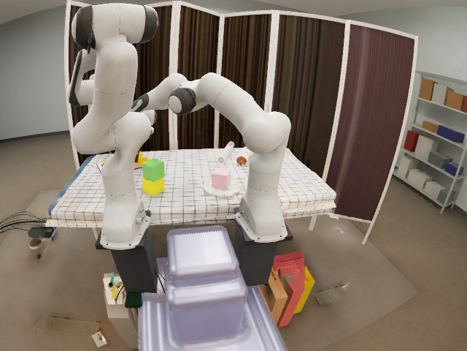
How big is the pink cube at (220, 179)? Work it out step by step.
True span ≈ 9.0 cm
Endpoints: (219, 188), (222, 169)
Span in pixels = √((222 - 219)² + (188 - 169)²) = 19 px
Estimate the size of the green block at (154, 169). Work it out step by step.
True span ≈ 9.6 cm
Endpoints: (142, 171), (164, 169)
Span in pixels = √((164 - 142)² + (171 - 169)²) = 22 px
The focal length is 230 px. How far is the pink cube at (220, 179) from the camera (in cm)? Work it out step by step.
Distance = focal length × true span / span in pixels = 230 × 9.0 / 19 = 108.9 cm
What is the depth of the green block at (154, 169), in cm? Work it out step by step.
Distance = focal length × true span / span in pixels = 230 × 9.6 / 22 = 100.4 cm
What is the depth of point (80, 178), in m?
1.063
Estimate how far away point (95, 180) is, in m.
1.063
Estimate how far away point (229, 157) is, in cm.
144.6
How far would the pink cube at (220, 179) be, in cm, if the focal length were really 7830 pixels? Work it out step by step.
Distance = focal length × true span / span in pixels = 7830 × 9.0 / 19 = 3708.9 cm
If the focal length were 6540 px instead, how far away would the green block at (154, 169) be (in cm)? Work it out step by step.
Distance = focal length × true span / span in pixels = 6540 × 9.6 / 22 = 2853.8 cm
